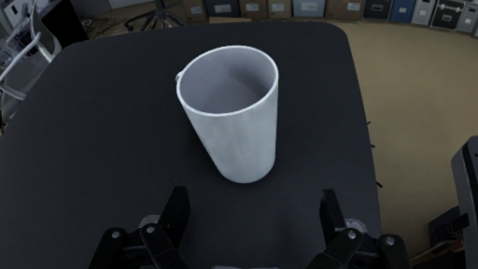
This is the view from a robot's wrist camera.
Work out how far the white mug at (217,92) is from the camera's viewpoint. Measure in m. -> 0.268 metres.
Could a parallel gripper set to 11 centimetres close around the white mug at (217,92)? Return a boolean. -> True
